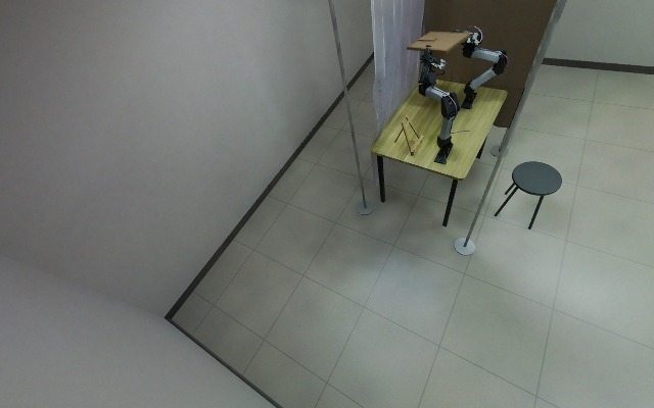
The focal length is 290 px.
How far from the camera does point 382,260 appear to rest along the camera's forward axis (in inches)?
99.77

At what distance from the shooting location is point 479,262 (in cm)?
236.0

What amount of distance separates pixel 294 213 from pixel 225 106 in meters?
1.204

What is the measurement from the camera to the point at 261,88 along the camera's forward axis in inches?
105.07

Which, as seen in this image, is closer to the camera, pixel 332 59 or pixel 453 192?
pixel 453 192

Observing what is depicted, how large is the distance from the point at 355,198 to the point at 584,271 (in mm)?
1900

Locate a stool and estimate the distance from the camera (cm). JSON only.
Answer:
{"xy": [535, 176], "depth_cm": 218.0}

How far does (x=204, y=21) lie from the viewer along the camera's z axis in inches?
79.97

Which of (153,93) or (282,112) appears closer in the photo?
(153,93)

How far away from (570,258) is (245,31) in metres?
3.109

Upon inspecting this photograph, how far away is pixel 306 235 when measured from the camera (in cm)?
283.9

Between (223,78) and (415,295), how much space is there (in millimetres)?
2297

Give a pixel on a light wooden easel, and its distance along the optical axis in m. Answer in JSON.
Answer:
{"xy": [408, 141], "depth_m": 2.112}

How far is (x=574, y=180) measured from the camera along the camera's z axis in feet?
8.546

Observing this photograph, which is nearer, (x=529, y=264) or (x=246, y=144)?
(x=529, y=264)

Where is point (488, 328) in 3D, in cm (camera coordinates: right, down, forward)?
(115.8, 89.5, 208.3)

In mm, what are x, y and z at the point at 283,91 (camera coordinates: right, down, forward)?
(-438, -1139, 2938)

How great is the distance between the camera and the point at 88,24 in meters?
1.515

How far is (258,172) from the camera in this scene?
3000 millimetres
